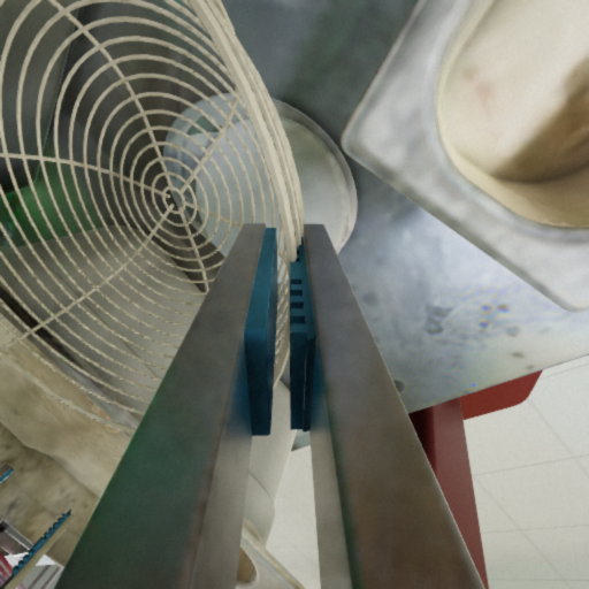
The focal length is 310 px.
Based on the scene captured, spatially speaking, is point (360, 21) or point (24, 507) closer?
point (360, 21)

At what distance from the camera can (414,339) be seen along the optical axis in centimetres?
24.9

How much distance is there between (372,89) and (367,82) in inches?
3.87

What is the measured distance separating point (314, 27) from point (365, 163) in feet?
0.406

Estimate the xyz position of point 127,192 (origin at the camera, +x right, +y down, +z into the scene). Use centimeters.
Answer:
(-14.9, -9.1, 27.5)

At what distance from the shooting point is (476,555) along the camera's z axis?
437 millimetres

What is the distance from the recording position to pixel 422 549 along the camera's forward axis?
20mm

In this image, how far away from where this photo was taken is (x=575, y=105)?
131mm

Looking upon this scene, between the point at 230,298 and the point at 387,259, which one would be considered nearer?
the point at 230,298

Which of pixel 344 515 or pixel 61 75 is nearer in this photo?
pixel 344 515

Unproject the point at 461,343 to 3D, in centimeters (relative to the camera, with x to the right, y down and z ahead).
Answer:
(12.8, 3.8, 23.7)

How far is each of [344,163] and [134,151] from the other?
0.177m

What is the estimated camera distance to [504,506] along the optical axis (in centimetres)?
144.1

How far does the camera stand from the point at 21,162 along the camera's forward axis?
0.887 ft

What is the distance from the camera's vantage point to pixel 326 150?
0.176 meters

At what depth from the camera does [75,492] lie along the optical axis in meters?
0.520

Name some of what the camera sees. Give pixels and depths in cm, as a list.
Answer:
- round wire basket (253, 106): 5.3 cm

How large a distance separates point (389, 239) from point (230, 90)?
0.486 ft
